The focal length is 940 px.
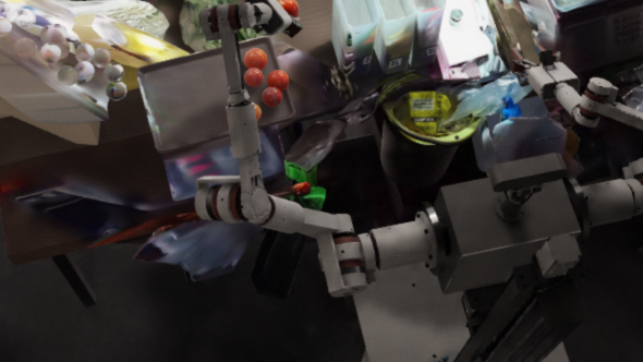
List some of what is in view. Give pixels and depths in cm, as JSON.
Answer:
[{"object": "translucent plastic bag", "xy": [482, 105], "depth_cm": 238.0}, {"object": "weighing scale", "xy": [581, 32], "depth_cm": 225.0}]

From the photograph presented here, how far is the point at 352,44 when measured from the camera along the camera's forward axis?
2.262m

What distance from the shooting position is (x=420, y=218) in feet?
6.935

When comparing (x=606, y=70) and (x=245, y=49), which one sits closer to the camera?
(x=245, y=49)

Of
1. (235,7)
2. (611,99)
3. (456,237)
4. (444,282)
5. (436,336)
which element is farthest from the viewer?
(436,336)

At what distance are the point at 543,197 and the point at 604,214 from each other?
0.165 meters

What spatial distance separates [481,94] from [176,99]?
78.8 centimetres

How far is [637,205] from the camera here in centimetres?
214.0

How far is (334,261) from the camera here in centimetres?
203.2

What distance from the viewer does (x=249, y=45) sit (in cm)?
214.5

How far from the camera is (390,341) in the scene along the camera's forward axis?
2.710m

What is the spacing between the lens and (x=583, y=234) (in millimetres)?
2097

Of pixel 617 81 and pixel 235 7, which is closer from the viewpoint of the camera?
pixel 235 7

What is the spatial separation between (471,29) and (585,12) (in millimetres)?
311

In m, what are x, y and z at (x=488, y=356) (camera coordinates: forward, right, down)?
(2.318, 0.409, 0.428)

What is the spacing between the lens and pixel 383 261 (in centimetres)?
206.5

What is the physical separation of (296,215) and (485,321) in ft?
1.818

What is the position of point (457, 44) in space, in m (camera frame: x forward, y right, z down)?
(2.403, 0.346, -0.349)
